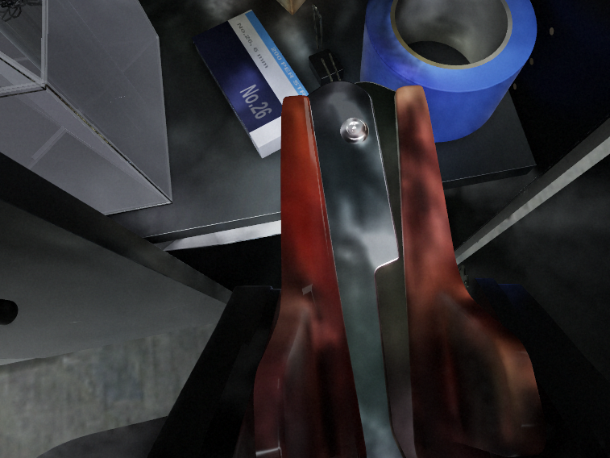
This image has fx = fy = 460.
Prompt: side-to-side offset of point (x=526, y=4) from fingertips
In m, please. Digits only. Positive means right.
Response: 0.121

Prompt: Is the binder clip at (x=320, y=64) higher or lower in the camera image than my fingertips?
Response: Higher.

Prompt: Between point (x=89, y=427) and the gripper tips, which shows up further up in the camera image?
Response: The gripper tips.

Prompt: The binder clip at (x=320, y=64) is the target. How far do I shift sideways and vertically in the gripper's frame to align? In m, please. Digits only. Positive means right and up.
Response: [-0.018, 0.054]

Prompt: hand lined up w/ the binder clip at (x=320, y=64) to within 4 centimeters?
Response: No.

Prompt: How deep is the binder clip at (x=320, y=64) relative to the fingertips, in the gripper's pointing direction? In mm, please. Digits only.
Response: 310

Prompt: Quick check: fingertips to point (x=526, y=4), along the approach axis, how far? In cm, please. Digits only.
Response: 26.3

